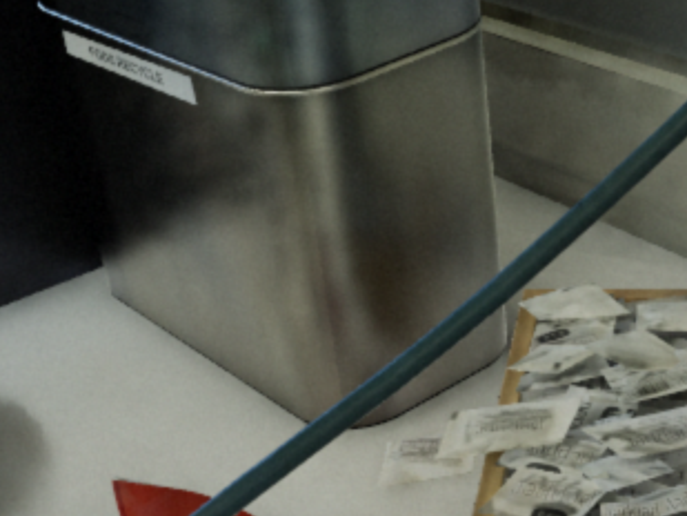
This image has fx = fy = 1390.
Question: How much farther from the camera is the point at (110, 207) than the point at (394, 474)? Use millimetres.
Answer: About 136 millimetres

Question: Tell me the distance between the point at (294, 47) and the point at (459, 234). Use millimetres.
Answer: About 127 millimetres

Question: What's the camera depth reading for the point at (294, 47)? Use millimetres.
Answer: About 552 millimetres

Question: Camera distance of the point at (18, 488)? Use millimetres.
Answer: About 631 millimetres

